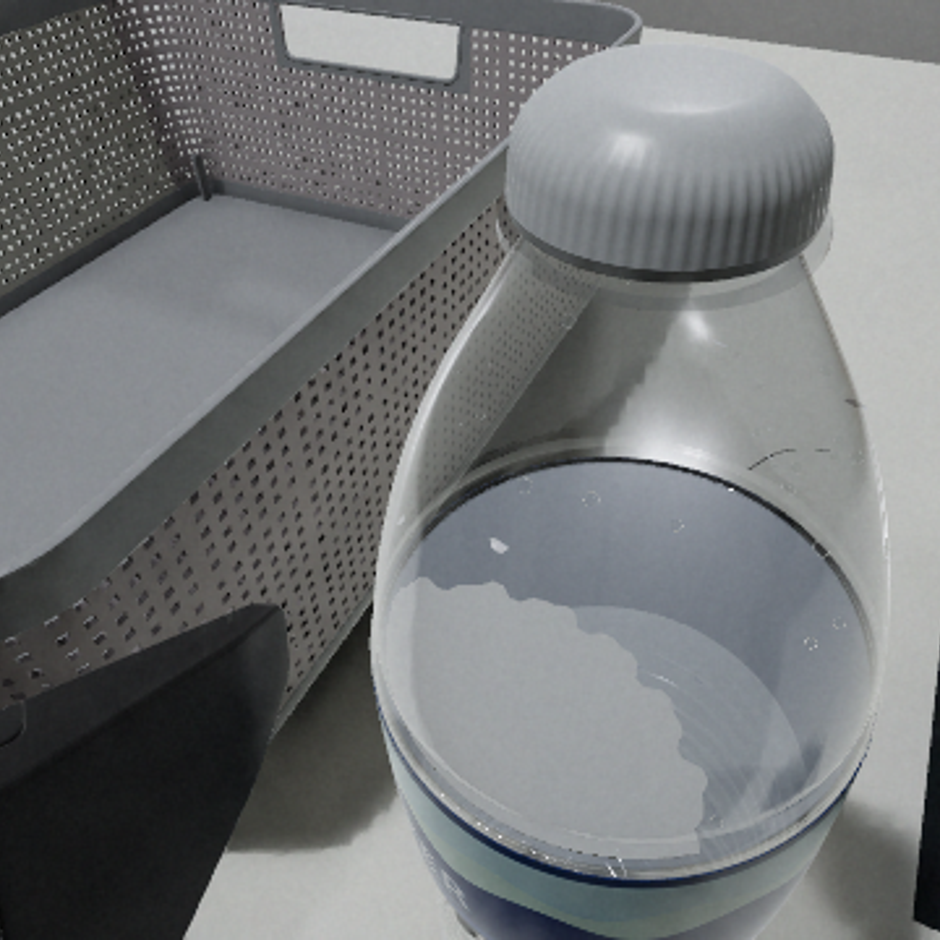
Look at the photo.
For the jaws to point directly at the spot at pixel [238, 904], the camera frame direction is down.
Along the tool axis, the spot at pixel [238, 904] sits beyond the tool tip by 75 millimeters.
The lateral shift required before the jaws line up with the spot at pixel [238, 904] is 89 millimeters left.
